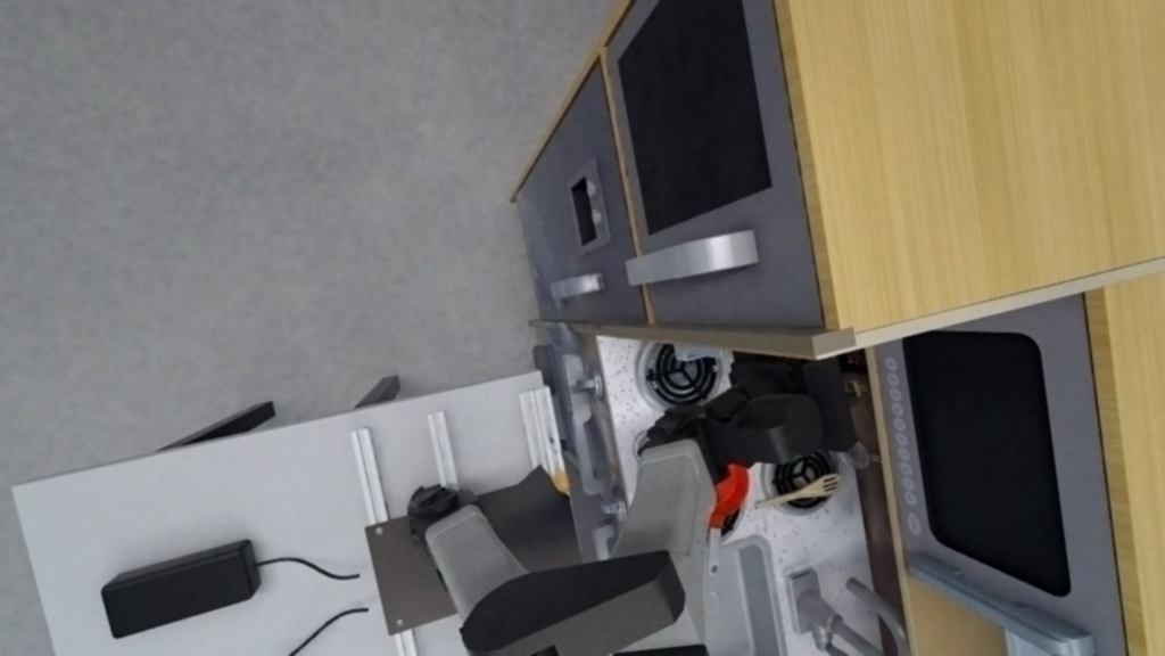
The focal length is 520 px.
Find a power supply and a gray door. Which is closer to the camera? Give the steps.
Power supply: at (162, 593), depth ≈ 53.9 cm
Gray door: at (573, 264), depth ≈ 83.3 cm
Comparison: 53.9 < 83.3
Closer: power supply
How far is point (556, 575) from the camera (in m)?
0.32
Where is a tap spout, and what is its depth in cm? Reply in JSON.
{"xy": [894, 624], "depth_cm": 63.6}
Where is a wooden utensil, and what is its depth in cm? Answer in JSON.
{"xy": [816, 485], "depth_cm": 80.5}
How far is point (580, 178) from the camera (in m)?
0.70
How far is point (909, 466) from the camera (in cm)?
54.7
